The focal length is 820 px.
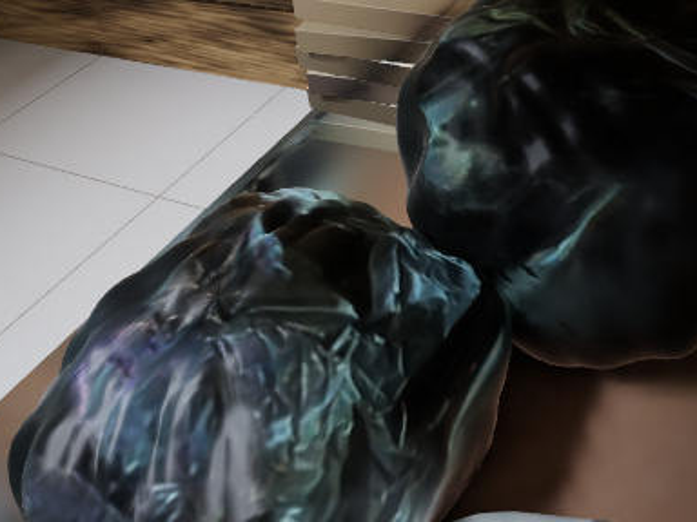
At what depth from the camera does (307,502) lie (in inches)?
17.90

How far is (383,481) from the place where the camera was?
470mm

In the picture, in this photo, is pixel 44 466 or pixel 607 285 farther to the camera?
pixel 607 285

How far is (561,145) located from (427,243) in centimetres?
12.5

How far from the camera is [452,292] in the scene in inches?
21.64

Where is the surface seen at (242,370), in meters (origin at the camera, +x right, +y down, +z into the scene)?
(-0.063, 0.065, 0.488)

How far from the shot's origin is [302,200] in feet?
2.001

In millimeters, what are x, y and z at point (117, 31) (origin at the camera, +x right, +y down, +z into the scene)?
(-394, -391, 1396)

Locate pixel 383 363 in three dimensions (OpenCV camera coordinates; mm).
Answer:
(21, 62, 499)

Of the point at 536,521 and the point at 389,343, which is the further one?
the point at 389,343

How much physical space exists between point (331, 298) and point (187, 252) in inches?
4.81

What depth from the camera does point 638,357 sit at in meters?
0.577

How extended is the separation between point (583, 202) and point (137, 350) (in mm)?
296

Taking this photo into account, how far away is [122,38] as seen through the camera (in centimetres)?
140.0

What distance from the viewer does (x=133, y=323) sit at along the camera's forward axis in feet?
1.753

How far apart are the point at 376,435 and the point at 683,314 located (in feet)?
0.726

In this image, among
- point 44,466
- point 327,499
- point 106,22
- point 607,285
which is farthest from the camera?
point 106,22

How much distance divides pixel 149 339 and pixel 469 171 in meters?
0.236

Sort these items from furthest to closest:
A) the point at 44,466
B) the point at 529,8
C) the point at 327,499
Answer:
the point at 529,8 → the point at 44,466 → the point at 327,499

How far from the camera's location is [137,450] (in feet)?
1.592

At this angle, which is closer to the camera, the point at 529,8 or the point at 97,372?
the point at 97,372

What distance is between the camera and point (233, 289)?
1.757 ft

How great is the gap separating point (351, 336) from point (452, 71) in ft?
0.676
